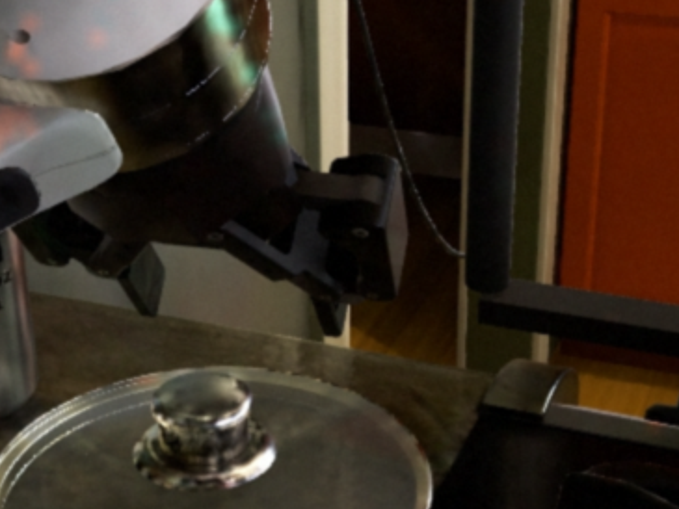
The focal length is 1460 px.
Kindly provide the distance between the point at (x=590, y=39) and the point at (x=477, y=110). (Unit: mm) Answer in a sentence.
The vector from the point at (x=590, y=39) to the point at (x=477, y=110) has a length of 1318 mm.
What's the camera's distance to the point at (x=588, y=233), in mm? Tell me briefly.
The point at (x=588, y=233) sits 2368 mm from the camera.
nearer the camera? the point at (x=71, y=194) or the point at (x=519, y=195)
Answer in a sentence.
Of the point at (x=71, y=194) and the point at (x=519, y=195), the one in front from the camera's view is the point at (x=71, y=194).
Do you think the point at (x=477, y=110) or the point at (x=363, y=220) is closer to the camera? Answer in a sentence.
For the point at (x=477, y=110) versus the point at (x=363, y=220), closer to the camera is the point at (x=363, y=220).
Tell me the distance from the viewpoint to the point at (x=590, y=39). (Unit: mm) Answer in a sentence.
The camera sees the point at (x=590, y=39) at a depth of 2234 mm.
